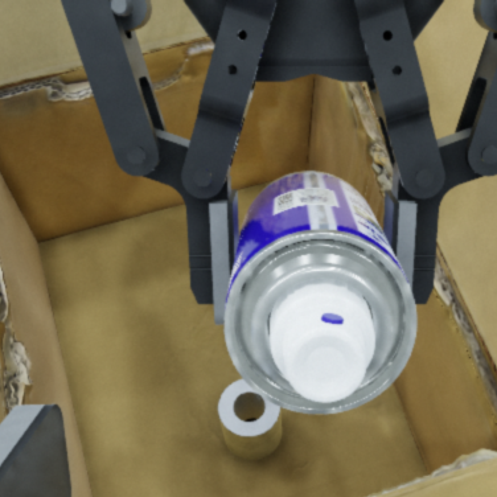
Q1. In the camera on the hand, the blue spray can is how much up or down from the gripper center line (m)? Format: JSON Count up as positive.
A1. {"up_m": 0.019}

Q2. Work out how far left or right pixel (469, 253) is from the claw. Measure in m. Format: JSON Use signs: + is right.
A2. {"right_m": 0.088}

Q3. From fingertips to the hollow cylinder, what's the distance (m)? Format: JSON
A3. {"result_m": 0.376}

